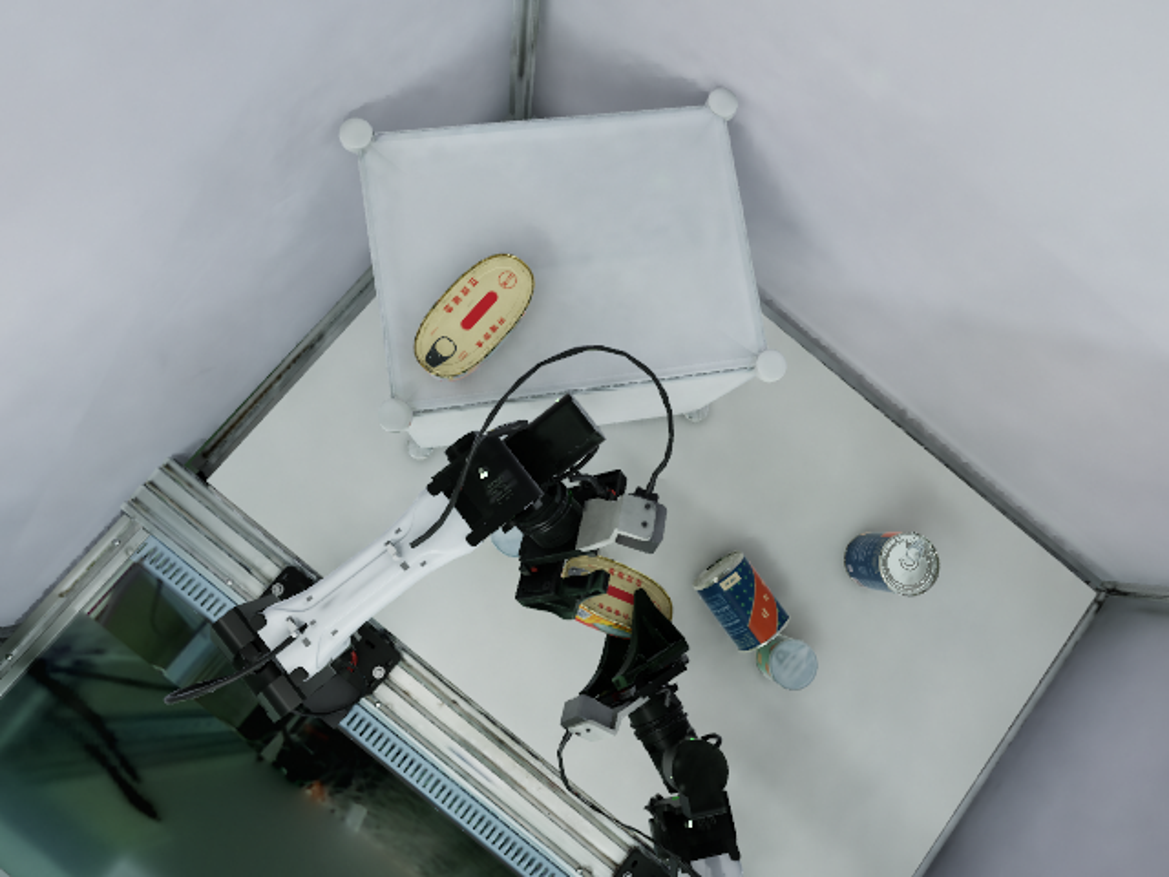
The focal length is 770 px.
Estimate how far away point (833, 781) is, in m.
1.10
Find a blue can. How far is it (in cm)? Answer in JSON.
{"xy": [746, 620], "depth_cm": 102.9}
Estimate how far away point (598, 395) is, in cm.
83.2
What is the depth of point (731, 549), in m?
1.12
